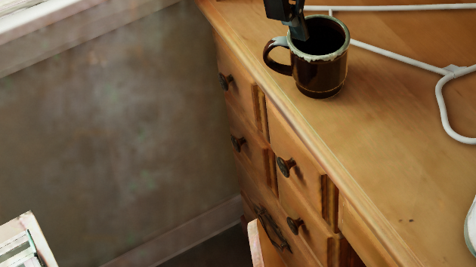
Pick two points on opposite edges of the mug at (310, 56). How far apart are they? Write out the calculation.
True span ≈ 9.3 cm
Endpoints: (293, 78), (340, 20)
Apparent span = √((340 - 293)² + (78 - 20)²) = 75 px
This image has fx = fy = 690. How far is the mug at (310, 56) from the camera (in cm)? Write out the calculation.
Depth = focal length · true span / apparent span = 690 · 9.3 / 75 = 85.6 cm
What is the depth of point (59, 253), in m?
1.365
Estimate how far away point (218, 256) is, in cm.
154.0
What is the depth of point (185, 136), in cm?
132.0
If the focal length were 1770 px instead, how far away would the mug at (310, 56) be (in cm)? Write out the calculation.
Depth = focal length · true span / apparent span = 1770 · 9.3 / 75 = 219.5 cm
